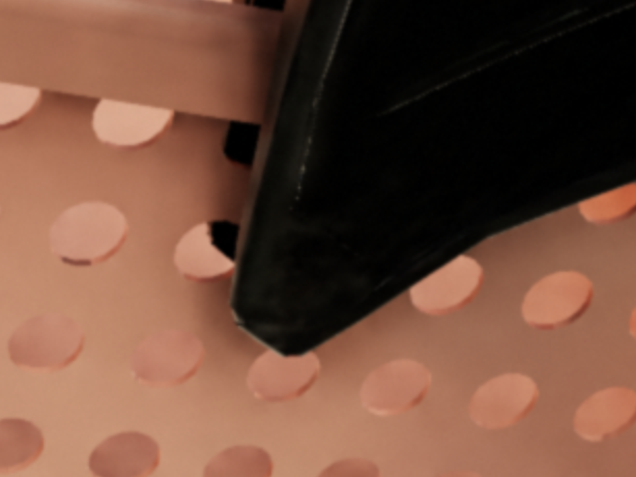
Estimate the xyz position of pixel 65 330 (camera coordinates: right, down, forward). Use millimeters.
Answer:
(-36, 13, 355)

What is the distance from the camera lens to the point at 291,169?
0.262m

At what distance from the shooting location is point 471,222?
0.273m

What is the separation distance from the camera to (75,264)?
278 millimetres

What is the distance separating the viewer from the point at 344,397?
302 mm

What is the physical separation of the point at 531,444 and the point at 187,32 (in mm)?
87

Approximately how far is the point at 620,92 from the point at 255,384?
109mm

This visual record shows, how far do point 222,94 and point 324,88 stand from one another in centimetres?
1.1

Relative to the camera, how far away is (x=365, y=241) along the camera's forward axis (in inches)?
10.76

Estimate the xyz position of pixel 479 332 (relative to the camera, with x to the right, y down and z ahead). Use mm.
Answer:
(19, 11, 300)

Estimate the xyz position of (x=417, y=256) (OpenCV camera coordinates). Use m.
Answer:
(0.011, 0.002, 0.276)

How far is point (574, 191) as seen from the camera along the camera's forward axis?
0.875 feet

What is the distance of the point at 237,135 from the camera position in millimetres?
277

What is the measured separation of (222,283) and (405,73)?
4.1 cm

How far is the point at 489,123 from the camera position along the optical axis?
0.266 meters

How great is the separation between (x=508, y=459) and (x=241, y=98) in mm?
77

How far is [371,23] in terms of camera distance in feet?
0.830
